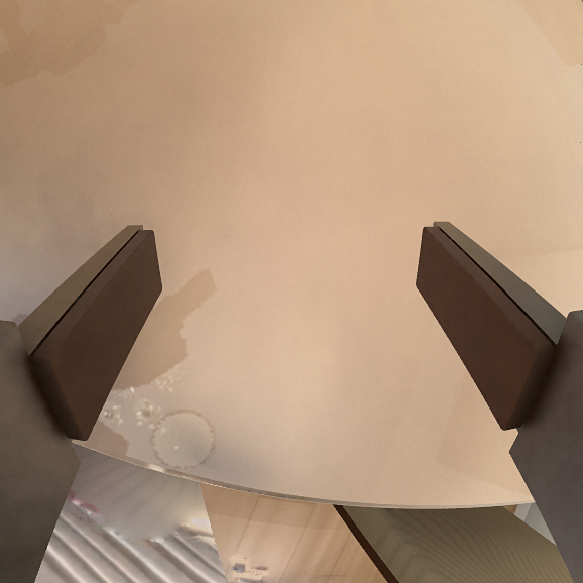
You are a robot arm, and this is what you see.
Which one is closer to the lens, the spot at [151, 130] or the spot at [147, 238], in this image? The spot at [147, 238]
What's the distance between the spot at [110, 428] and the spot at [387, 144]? 196mm
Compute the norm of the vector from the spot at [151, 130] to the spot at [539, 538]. 754mm
